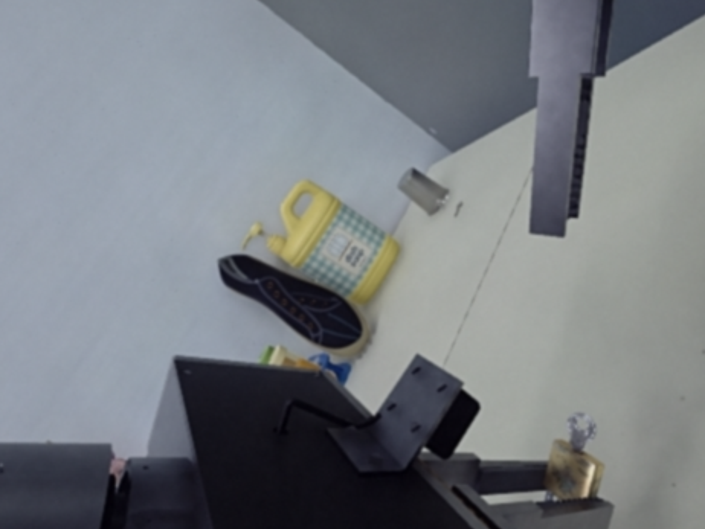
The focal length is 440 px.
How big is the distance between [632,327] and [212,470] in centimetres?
30.7

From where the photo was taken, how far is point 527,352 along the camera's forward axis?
0.393m

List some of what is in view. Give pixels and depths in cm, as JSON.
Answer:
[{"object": "silver metal cup", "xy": [434, 200], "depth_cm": 76.4}, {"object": "yellow detergent bottle", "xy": [315, 240], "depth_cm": 77.0}, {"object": "brass padlock", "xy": [566, 459], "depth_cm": 21.1}]

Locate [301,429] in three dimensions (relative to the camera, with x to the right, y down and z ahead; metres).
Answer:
(-0.017, 0.058, 0.161)

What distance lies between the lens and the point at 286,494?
0.121 m

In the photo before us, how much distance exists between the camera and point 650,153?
38.8 cm

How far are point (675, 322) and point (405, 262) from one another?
0.504 meters

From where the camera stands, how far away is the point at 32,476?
106 mm

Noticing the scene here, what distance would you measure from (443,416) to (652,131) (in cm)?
40.3

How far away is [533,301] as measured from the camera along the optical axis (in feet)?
1.387

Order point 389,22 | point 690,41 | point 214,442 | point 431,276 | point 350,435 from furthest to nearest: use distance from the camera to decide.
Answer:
point 389,22
point 431,276
point 690,41
point 350,435
point 214,442

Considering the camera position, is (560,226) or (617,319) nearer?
(560,226)

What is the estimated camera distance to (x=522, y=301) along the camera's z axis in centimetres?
43.7

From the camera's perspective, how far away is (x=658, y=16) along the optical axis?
0.956 metres

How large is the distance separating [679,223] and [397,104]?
2.390 feet

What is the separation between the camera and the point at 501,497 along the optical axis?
1.104 ft

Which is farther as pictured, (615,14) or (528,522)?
(615,14)

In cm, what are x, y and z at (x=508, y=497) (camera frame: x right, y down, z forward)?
(11.8, 17.3, 33.1)
